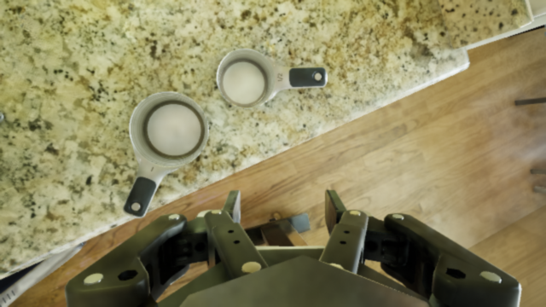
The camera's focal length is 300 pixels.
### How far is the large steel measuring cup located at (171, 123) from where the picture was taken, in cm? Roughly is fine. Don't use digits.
thirty-nine centimetres

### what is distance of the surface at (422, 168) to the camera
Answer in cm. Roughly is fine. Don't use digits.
one hundred fifty centimetres

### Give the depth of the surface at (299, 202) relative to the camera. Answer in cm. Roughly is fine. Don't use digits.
one hundred thirty-nine centimetres

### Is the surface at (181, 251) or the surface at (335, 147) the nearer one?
the surface at (181, 251)

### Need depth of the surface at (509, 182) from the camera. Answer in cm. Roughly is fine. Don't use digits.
one hundred sixty-one centimetres

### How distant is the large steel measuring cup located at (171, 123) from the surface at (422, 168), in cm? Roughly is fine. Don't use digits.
one hundred forty-two centimetres

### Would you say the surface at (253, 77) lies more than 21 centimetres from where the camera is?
yes

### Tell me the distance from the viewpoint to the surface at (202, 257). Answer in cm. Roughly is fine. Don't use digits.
fourteen centimetres

